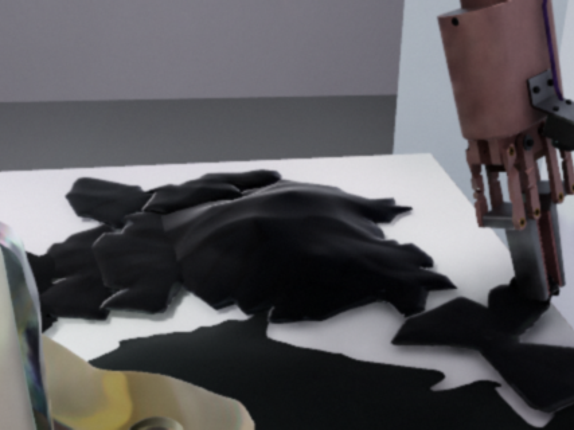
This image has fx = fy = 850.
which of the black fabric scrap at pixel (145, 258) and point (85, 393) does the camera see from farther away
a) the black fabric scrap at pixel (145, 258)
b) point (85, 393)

a

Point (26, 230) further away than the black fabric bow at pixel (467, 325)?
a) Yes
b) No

a

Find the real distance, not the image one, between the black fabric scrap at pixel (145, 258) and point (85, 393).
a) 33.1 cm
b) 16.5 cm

a

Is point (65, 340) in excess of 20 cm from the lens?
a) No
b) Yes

b

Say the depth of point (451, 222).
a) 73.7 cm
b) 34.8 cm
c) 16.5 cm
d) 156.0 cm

a

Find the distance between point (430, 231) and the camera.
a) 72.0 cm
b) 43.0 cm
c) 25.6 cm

a

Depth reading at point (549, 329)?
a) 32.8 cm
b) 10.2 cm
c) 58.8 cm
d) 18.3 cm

c

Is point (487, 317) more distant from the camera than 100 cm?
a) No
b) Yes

a

